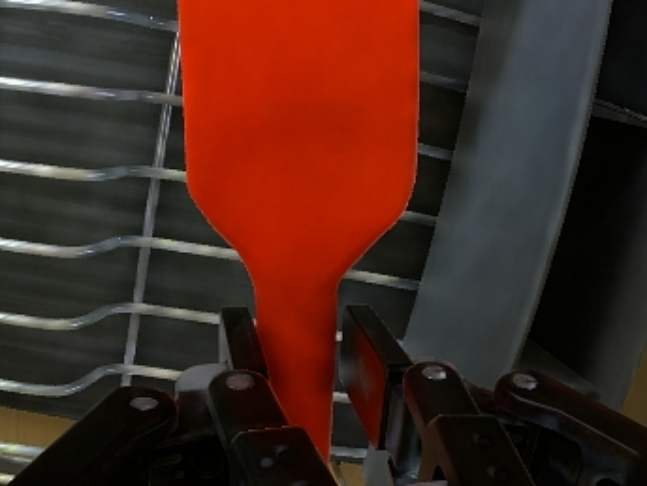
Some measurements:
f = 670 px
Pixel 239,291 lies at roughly 0.308 m from the camera.
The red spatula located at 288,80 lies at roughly 0.145 m from the camera.
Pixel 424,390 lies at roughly 0.124 m from the camera.
